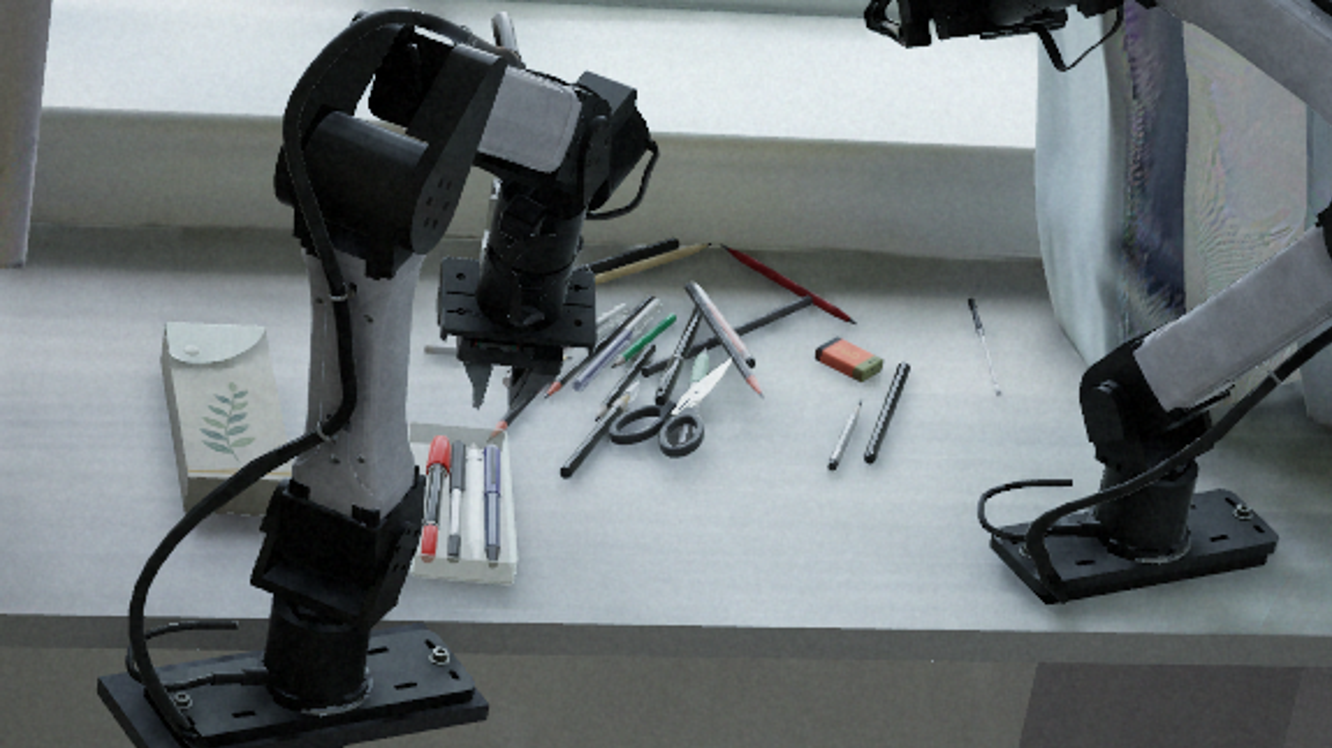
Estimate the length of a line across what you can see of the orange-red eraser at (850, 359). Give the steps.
Physical size: about 4.6 cm
Edge pixels: (820, 345), (877, 373)
Apparent size = sqrt((877 - 820)^2 + (373 - 345)^2) = 64 px
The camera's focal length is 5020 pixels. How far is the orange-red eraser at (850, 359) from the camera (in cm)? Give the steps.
Distance from the camera = focal length * physical size / apparent size = 5020 * 4.6 / 64 = 360.8 cm
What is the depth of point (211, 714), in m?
3.047
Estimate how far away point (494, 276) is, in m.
3.192
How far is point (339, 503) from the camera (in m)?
3.010
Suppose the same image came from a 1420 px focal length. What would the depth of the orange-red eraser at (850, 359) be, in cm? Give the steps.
Distance from the camera = focal length * physical size / apparent size = 1420 * 4.6 / 64 = 102.1 cm
